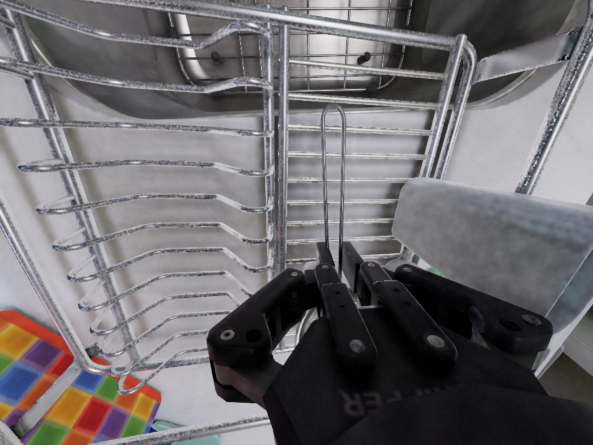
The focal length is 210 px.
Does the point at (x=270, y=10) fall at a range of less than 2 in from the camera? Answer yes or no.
No

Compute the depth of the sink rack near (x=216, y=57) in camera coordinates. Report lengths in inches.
12.4 in

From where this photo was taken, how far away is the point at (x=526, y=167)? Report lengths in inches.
5.3 in

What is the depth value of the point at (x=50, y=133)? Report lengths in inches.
5.2 in

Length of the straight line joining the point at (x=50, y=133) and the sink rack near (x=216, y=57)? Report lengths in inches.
10.4 in

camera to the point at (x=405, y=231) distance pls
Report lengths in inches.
7.3 in

